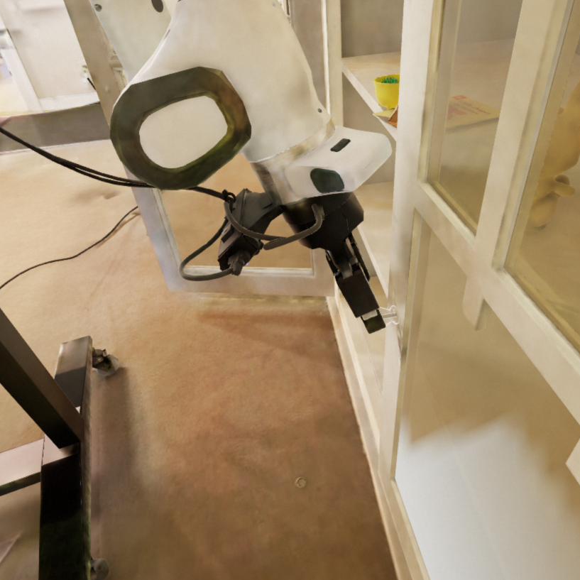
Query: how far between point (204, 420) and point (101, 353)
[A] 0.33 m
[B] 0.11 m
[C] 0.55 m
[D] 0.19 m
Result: A
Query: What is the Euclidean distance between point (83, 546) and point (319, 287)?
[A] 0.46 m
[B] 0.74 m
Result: B
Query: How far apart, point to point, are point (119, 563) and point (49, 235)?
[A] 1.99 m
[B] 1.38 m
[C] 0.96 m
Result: B
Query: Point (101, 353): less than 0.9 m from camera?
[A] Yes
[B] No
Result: B
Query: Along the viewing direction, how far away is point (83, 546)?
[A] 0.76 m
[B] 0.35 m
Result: A
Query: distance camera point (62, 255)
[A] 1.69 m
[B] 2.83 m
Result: A
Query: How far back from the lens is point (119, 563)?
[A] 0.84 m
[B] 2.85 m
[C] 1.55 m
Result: A
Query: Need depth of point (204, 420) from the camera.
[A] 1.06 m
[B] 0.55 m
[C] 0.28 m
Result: A
